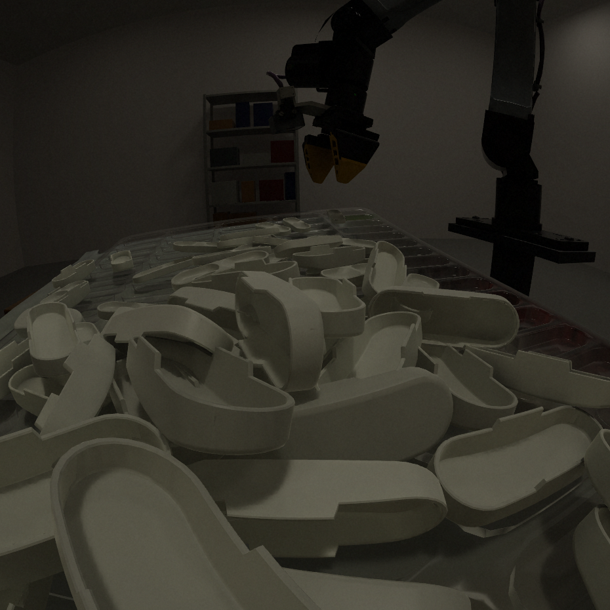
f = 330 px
Depth to the shell at pixel (325,513), please. Measure in metres. No need to be exact. Answer: 0.05 metres
Depth to point (86,261), please. Measure in metres. No need to be exact. Answer: 0.31 metres
Which would the camera see as farther away: point (431,374) or point (384,299)? Answer: Point (384,299)
Please compare point (565,418) and point (505,98) and say which is nearer to the camera. Answer: Point (565,418)
Point (177,357) and point (370,18): which of them is farther from the lens? Answer: Point (370,18)
how far the shell at pixel (325,513) from point (505,98)
Measure in metres. No need to be exact. Answer: 0.43 metres
how far away is point (177,357) from point (565,418)
Measure in metres. No need to be exact. Answer: 0.13 metres
